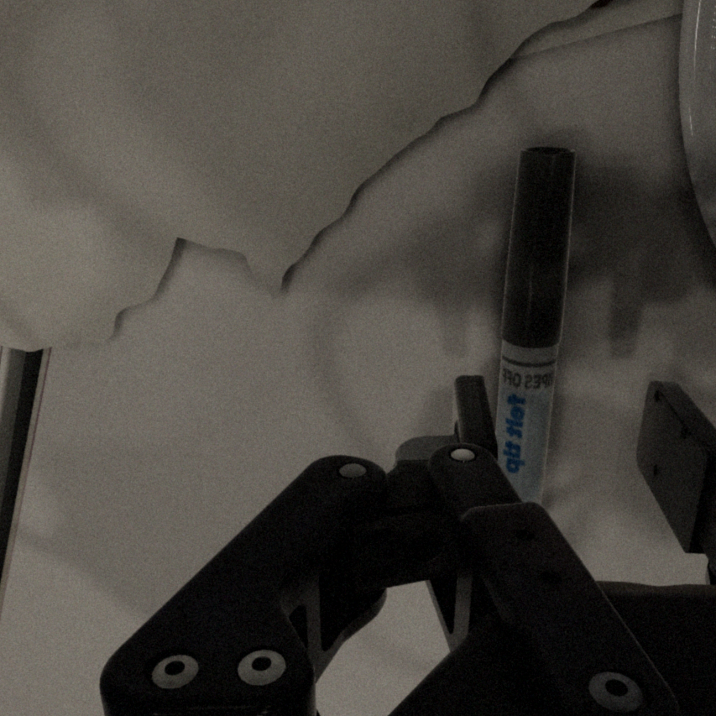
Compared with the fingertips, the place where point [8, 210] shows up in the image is higher.
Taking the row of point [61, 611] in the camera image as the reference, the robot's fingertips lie above it.
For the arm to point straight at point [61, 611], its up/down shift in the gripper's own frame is 3.6 inches down.
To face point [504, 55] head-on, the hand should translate 0.6 inches to the left and 3.0 inches up.
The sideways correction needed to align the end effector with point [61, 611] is 5.9 inches to the left.
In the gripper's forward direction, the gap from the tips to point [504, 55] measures 0.8 inches.
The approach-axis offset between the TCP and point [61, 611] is 1.1 inches.
